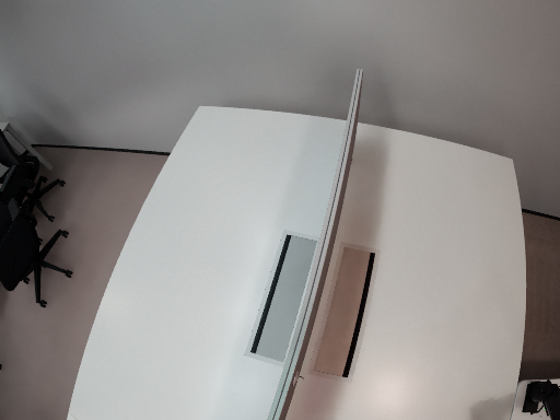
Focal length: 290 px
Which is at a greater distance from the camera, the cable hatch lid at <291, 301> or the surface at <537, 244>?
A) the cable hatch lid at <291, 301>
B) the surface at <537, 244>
B
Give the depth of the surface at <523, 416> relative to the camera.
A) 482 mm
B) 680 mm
A
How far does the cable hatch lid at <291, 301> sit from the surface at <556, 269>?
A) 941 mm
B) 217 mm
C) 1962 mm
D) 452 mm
C
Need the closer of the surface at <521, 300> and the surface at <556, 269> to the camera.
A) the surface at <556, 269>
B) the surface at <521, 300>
B
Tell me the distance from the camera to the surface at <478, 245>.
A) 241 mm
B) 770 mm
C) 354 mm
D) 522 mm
B
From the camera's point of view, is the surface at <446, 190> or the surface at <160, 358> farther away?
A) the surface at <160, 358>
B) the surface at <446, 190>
B
